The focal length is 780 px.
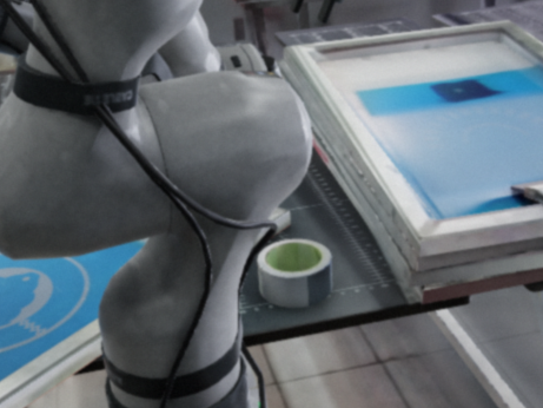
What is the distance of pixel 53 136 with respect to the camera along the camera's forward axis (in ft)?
1.59

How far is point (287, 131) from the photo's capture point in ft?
1.82

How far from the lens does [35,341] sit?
3.264 ft

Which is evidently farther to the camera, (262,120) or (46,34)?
(262,120)

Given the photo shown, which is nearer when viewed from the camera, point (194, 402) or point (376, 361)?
point (194, 402)

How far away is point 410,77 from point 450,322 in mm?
1011

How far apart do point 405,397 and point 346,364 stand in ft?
0.66

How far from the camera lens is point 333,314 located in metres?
1.02

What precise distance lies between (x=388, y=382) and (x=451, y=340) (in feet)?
0.72

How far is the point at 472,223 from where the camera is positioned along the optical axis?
0.99m

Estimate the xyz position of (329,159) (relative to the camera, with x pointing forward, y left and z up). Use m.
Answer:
(1.310, -0.096, 0.074)

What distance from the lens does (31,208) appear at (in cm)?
49.2

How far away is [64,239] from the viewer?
511 mm

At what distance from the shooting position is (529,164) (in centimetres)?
115.7

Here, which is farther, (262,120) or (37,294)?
(37,294)

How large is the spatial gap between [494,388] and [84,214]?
5.520ft

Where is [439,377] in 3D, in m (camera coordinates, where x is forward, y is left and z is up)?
(2.138, -0.455, -0.470)
